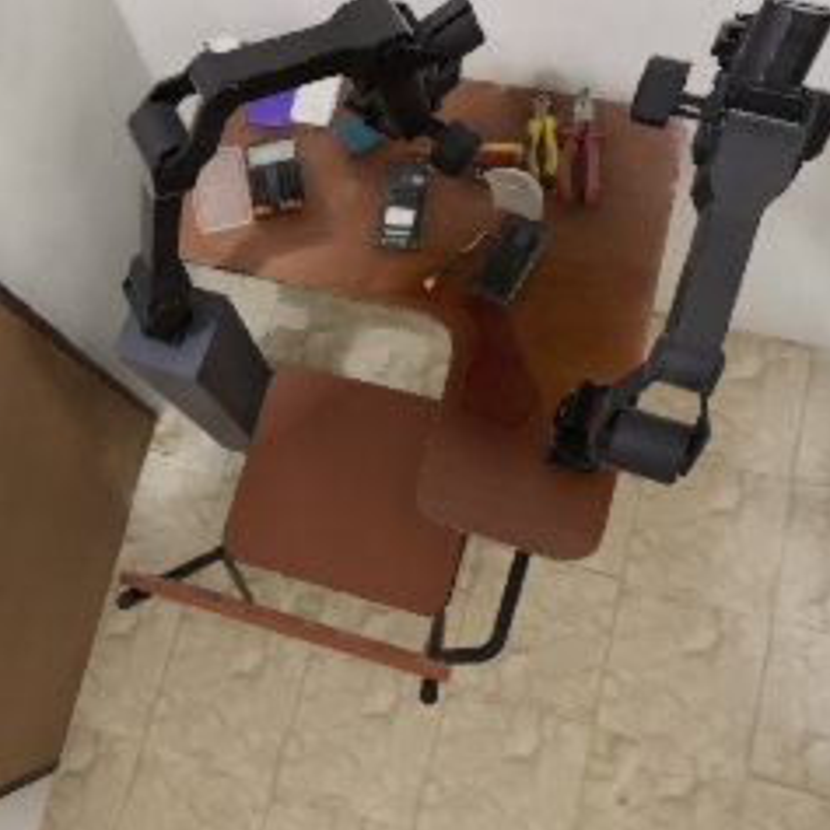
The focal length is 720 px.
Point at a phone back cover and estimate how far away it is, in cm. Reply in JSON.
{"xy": [499, 271], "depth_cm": 105.9}
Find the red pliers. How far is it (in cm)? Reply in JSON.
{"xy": [593, 166], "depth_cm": 105.9}
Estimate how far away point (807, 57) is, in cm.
58.2
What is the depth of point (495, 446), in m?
1.007
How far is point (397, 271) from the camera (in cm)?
107.7
